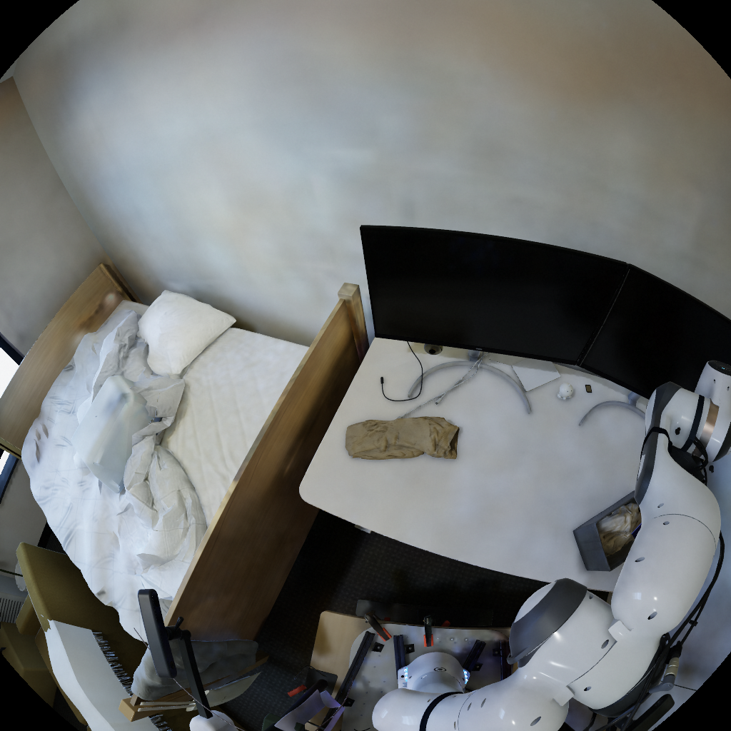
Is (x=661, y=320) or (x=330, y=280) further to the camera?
(x=330, y=280)

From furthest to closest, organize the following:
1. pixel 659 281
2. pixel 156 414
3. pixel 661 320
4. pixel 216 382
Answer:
pixel 216 382 → pixel 156 414 → pixel 661 320 → pixel 659 281

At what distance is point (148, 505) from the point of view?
3.039ft

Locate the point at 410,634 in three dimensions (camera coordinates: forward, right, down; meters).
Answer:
(0.644, 0.120, 0.725)

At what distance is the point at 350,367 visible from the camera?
1.27m

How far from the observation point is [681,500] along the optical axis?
20.3 cm

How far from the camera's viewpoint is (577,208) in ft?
1.94

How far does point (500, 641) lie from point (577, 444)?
64.1 cm

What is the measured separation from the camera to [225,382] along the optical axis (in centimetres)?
135.9

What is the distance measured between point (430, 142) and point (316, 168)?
0.35 meters

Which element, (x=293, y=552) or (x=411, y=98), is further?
(x=293, y=552)

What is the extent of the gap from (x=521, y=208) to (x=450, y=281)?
28.0 cm

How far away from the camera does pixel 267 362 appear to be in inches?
55.19

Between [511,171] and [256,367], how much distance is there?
1.24 m

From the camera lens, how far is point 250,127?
2.401ft

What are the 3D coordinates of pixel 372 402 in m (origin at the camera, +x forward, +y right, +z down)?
(1.039, 0.022, 0.122)

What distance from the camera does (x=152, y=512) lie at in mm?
920
